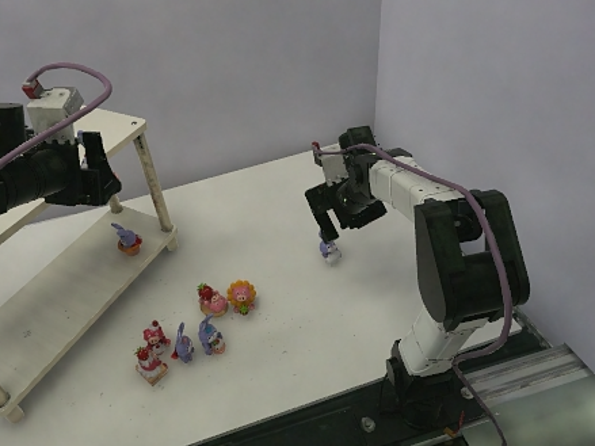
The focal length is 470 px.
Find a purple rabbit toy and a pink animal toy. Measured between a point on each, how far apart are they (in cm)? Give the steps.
Purple rabbit toy: at (186, 342), depth: about 87.6 cm
Pink animal toy: at (245, 298), depth: about 94.9 cm
Gap across the image: about 12.7 cm
Depth gap = 94.9 - 87.6 = 7.3 cm
Distance = sqrt(gap across the image^2 + depth gap^2) = sqrt(12.7^2 + 7.3^2) = 14.6 cm
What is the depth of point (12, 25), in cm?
101.0
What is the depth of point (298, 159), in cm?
136.0
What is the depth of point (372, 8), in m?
1.180
